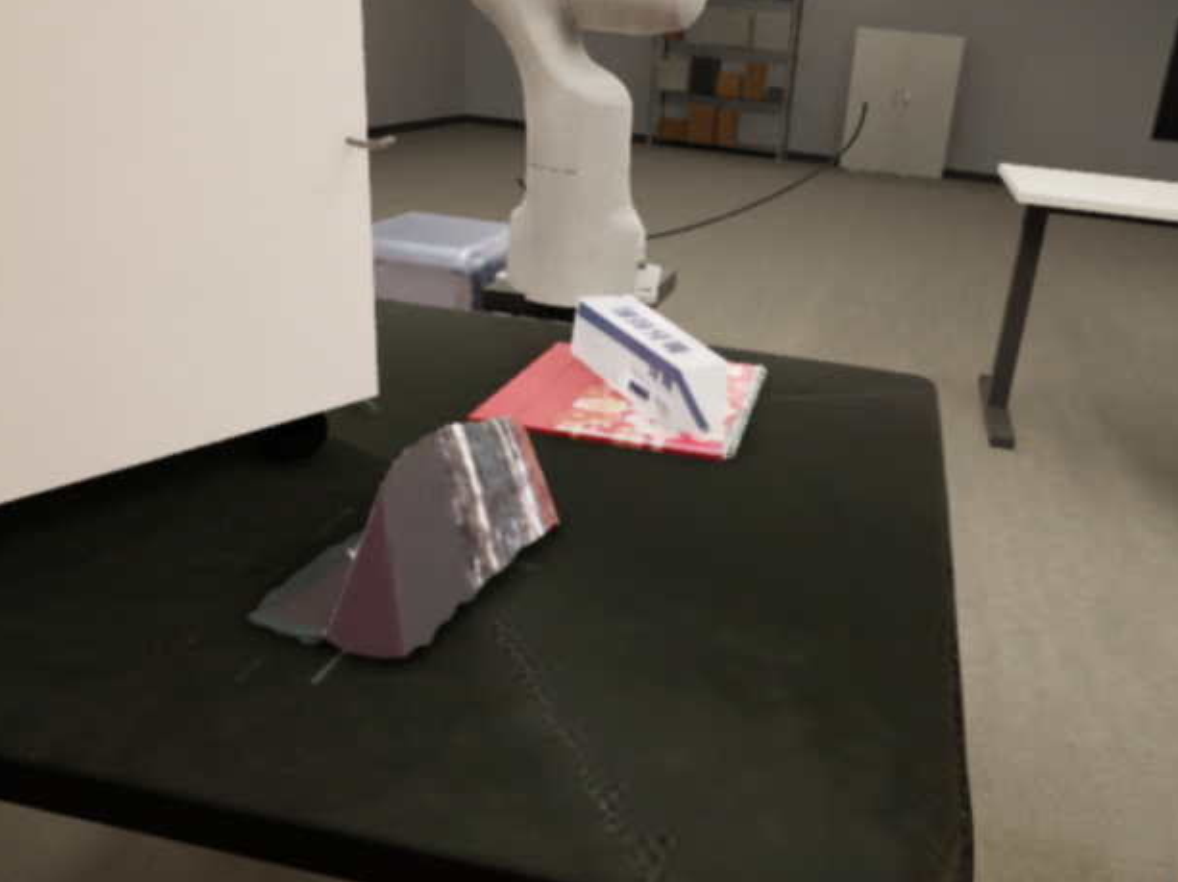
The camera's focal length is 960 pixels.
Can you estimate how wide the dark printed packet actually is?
Looks like 6.9 centimeters.
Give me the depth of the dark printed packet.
Estimated at 52.1 centimeters.
